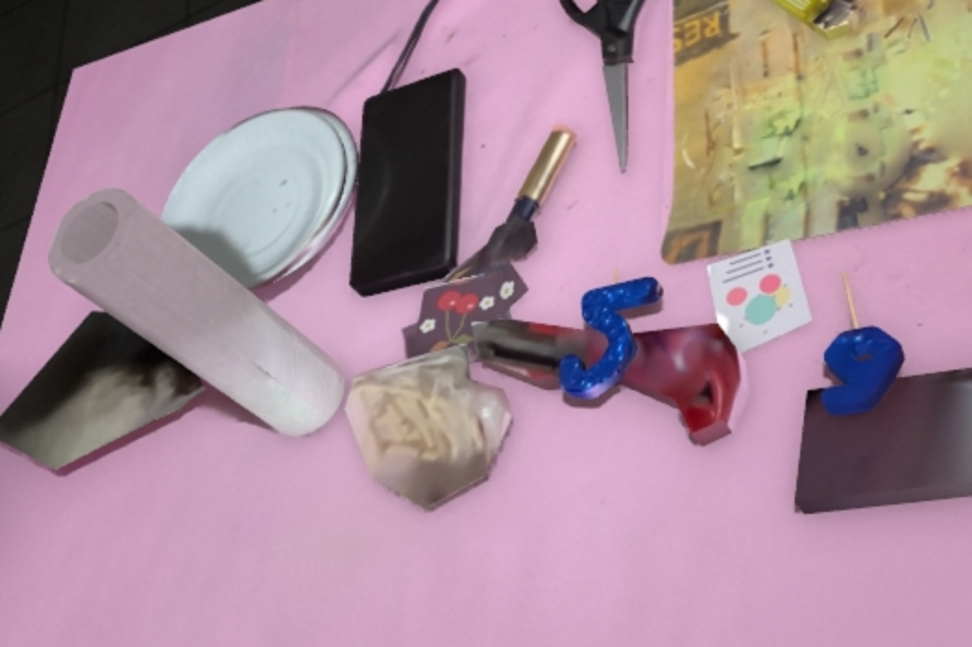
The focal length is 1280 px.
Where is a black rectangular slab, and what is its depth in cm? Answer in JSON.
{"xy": [403, 139], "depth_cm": 89.2}
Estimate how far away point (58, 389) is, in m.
0.908
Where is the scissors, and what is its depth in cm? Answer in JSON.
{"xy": [627, 12], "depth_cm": 85.5}
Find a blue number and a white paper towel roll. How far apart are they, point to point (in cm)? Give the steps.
Blue number: at (867, 392), depth ~ 61.5 cm
White paper towel roll: at (141, 283), depth ~ 67.8 cm
Difference in the image plane ~ 36.7 cm
Depth difference = 67.8 - 61.5 = 6.3 cm
Straight-line distance = sqrt(difference in the image plane**2 + depth difference**2) = sqrt(36.7**2 + 6.3**2) = 37.2 cm
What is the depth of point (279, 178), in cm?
92.7
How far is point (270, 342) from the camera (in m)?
0.756
